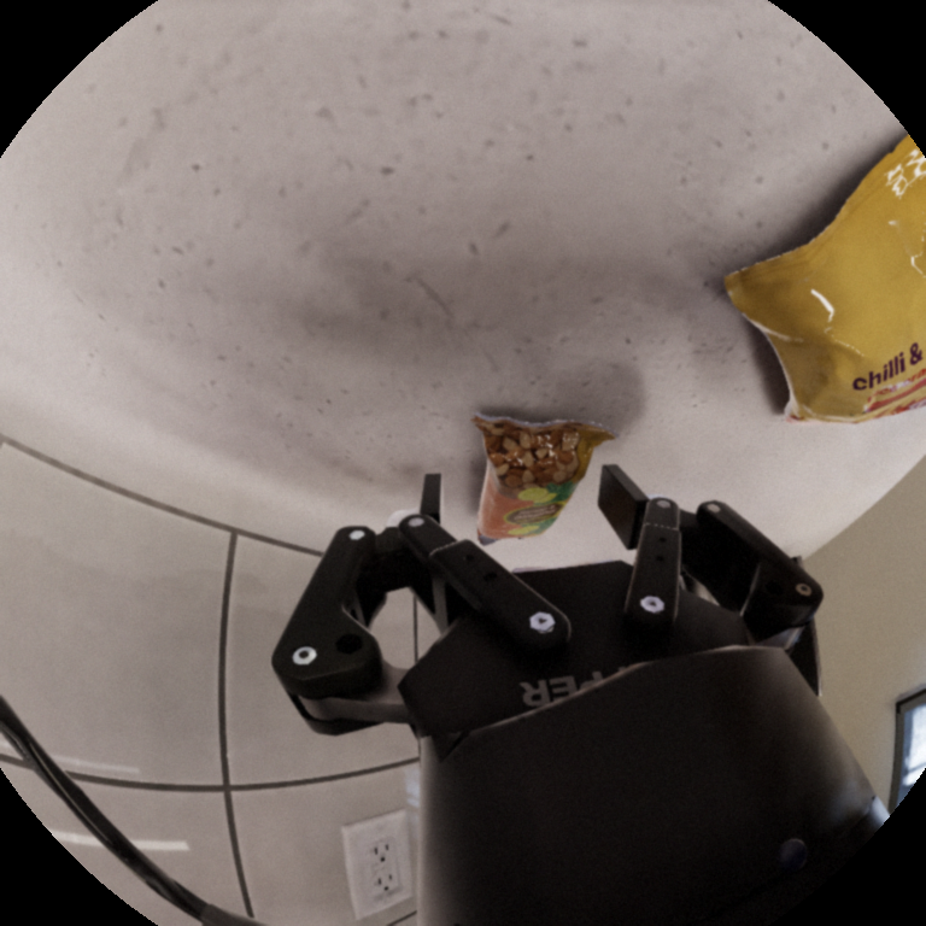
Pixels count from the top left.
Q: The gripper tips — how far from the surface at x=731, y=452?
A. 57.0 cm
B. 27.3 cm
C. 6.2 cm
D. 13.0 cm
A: D
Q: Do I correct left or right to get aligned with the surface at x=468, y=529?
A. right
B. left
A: B
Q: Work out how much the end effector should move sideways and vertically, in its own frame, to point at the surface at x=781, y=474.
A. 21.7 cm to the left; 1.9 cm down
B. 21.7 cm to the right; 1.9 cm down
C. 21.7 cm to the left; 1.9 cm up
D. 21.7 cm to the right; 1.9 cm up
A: B
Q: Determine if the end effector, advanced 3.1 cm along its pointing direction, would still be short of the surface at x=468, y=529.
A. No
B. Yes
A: B
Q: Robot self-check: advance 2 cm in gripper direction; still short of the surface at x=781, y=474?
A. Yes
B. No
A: A
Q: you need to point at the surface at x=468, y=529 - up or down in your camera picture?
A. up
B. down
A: B
